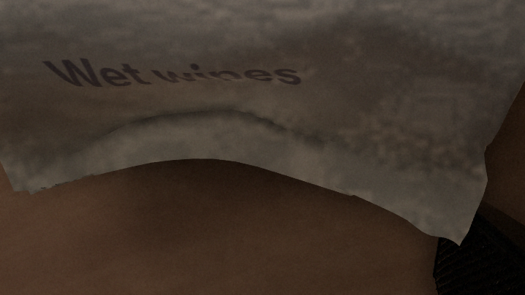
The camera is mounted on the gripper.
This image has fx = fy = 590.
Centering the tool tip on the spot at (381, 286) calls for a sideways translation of 4.3 cm right.
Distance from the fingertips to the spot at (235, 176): 3.0 cm.
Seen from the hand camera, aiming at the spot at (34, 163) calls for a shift up.
